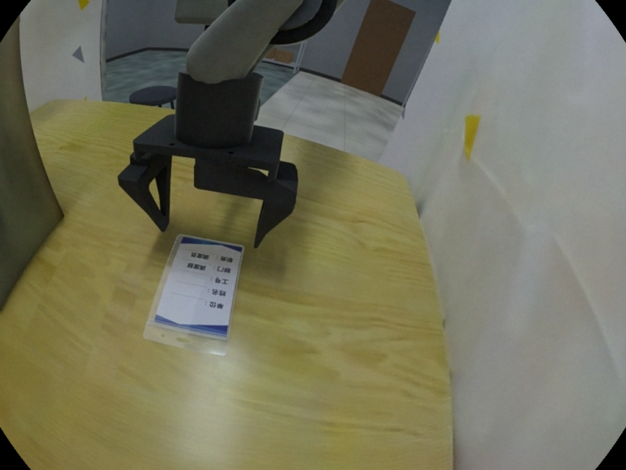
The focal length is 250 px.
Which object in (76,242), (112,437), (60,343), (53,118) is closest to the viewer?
(112,437)

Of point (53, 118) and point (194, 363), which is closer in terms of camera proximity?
point (194, 363)

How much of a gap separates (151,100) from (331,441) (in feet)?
5.098

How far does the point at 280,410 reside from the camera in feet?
0.540

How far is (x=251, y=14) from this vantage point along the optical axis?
0.084 metres

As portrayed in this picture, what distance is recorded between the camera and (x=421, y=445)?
0.161m

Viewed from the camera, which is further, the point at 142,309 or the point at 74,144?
the point at 74,144

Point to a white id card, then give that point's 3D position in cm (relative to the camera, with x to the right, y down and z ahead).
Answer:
(195, 313), at (-10.3, 6.8, 19.7)

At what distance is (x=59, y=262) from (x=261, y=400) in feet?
0.821

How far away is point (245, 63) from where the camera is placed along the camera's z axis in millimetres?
111

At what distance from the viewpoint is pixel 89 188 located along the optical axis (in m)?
0.245

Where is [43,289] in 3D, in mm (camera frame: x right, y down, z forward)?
(-272, 55, 146)

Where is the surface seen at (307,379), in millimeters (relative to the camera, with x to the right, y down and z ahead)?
(-5, 121, 188)

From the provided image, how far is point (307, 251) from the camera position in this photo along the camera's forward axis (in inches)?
11.21

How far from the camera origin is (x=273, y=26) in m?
0.092

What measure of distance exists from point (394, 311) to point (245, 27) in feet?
0.915

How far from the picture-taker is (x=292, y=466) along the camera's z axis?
0.134 meters

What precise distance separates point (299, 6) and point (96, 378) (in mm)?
286
